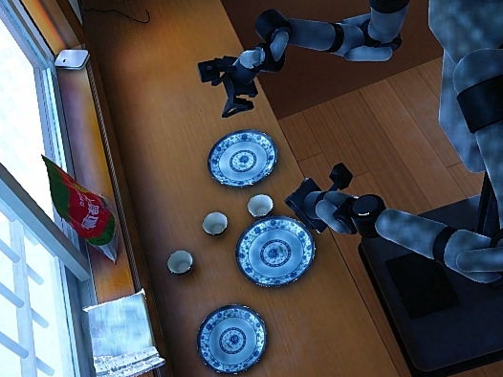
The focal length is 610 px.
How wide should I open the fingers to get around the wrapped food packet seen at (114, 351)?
about 13 centimeters
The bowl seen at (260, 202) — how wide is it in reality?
about 6 centimeters
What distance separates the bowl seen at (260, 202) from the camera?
about 146 centimeters
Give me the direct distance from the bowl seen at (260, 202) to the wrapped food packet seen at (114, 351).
about 50 centimeters
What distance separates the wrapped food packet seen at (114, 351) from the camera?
about 121 centimeters
